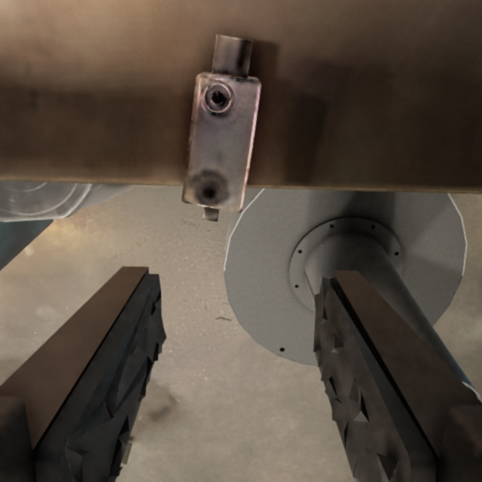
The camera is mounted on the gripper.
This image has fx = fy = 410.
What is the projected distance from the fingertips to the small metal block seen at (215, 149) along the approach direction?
0.06 meters
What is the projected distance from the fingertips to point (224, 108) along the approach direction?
0.06 meters
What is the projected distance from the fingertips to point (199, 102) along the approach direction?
0.06 meters
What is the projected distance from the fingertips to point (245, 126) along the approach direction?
0.06 meters
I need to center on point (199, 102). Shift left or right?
left
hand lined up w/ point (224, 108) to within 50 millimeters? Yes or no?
yes
